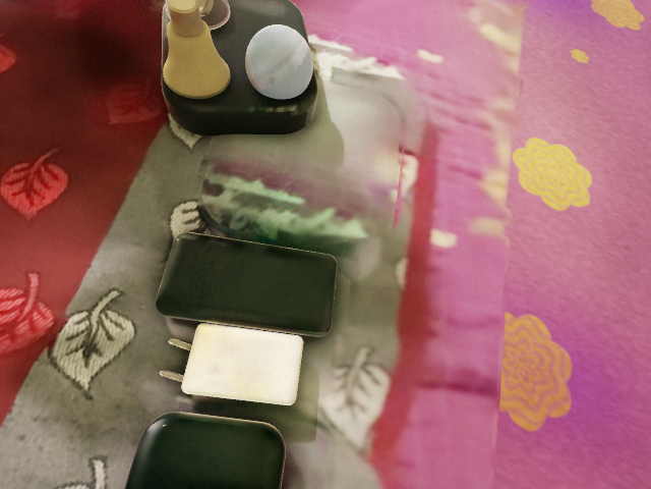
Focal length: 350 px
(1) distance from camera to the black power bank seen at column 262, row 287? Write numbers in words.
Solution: twenty-six centimetres
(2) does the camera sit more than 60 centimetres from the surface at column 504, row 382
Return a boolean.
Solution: false
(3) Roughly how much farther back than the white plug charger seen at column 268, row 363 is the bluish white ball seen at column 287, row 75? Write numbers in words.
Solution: six centimetres
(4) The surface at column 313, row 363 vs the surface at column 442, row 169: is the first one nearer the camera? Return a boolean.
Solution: true
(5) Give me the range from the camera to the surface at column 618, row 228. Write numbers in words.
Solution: thirty-six centimetres
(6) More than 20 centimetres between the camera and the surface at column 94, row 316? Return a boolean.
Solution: true
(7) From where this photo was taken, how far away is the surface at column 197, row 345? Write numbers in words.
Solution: twenty-three centimetres
